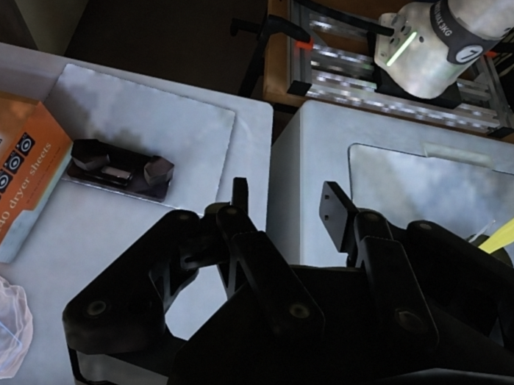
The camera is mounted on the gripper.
[request] In the real world, how long is the black holder?
[A] 3cm
[B] 7cm
[C] 2cm
[D] 14cm
[reply] [D] 14cm
[request] Quick one: depth of the black holder?
[A] 9cm
[B] 4cm
[C] 43cm
[D] 20cm
[reply] [C] 43cm
